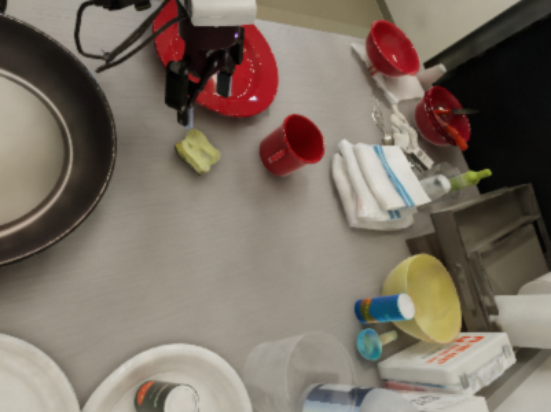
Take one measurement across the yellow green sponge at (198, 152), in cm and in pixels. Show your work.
True span ~ 6.0 cm
Opposite edges: (184, 138), (211, 165)
Span in the image = sqrt((211 - 184)**2 + (165 - 138)**2) = 38 px
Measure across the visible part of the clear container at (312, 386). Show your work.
True span ~ 14.5 cm
Opposite edges: (248, 353), (356, 398)
Span in the image = sqrt((356 - 248)**2 + (398 - 353)**2) = 117 px
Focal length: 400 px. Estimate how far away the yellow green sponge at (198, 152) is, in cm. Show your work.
Distance = focal length * true span / span in the image = 400 * 6.0 / 38 = 63.2 cm
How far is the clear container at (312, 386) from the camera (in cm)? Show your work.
Distance = focal length * true span / span in the image = 400 * 14.5 / 117 = 49.6 cm
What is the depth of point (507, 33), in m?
1.03
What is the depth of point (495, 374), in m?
0.62
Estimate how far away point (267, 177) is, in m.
0.70
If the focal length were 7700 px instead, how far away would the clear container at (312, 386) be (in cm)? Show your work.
Distance = focal length * true span / span in the image = 7700 * 14.5 / 117 = 954.3 cm
